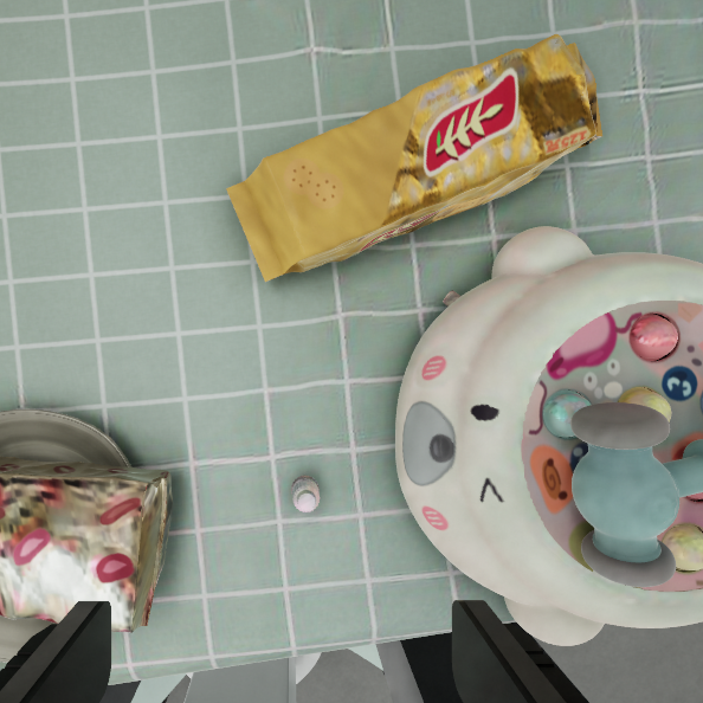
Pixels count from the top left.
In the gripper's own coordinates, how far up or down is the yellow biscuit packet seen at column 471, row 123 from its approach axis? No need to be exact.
19 centimeters up.

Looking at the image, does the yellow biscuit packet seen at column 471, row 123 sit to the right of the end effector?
Yes.

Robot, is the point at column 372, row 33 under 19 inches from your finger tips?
Yes.

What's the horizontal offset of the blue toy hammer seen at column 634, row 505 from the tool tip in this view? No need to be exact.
14 centimeters right.

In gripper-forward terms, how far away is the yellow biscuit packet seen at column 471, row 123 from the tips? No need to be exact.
About 11 centimeters.

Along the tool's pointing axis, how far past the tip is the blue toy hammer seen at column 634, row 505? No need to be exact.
About 6 centimeters.

